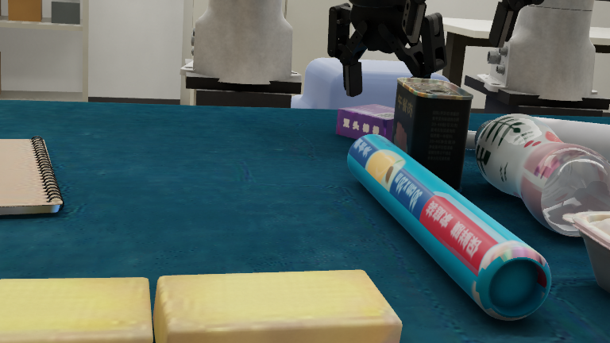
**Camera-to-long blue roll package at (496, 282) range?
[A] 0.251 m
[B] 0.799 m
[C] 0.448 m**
C

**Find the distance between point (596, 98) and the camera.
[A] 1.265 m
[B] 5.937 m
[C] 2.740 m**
A

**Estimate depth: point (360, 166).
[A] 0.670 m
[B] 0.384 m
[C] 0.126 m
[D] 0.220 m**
A

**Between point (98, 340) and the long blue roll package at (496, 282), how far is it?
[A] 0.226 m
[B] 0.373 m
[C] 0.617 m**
A

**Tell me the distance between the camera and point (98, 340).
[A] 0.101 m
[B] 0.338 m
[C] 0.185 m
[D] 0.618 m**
B

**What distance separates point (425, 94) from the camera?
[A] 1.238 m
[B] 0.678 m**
B

